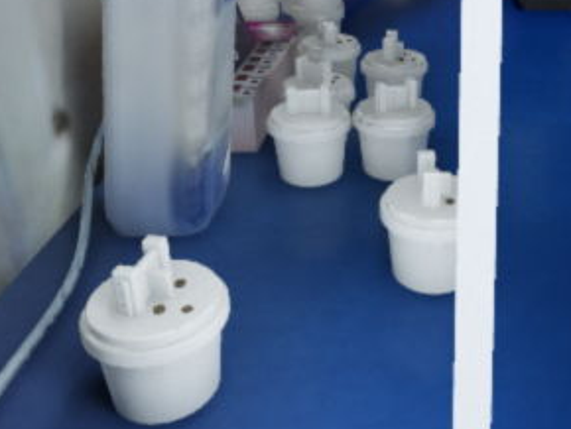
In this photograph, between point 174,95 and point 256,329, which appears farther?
point 174,95

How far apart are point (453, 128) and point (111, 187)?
0.770 feet

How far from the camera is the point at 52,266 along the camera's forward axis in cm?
35.8

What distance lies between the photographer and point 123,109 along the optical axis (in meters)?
0.342

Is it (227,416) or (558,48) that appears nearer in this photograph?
(227,416)

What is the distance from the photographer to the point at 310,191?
0.404 metres

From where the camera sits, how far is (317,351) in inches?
11.30

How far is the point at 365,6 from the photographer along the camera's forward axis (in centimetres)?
80.4

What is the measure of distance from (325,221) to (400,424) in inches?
5.62

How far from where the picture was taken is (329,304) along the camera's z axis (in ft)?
1.025

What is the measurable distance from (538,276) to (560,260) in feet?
0.061

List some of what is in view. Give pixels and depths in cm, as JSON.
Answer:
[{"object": "translucent plastic bottle", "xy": [158, 142], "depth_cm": 34.7}]

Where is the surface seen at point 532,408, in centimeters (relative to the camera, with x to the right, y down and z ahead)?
(9.0, 7.0, 24.9)

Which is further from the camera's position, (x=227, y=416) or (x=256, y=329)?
(x=256, y=329)

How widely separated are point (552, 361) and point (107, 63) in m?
0.240

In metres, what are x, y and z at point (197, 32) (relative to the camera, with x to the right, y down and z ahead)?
(-0.041, -0.086, 0.322)

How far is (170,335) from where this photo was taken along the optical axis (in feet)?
0.789

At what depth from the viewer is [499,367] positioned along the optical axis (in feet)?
0.880
